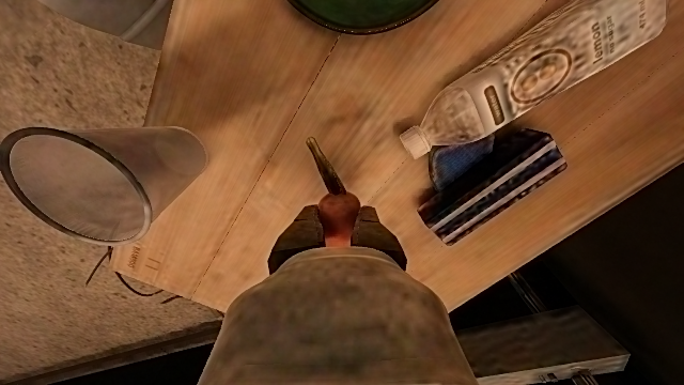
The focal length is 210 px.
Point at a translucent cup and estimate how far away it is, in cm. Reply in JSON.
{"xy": [82, 200], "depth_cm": 19.7}
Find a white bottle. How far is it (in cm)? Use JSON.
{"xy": [528, 65], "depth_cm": 17.8}
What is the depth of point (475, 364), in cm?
60.0
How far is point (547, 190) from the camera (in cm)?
29.6
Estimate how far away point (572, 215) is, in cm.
31.5
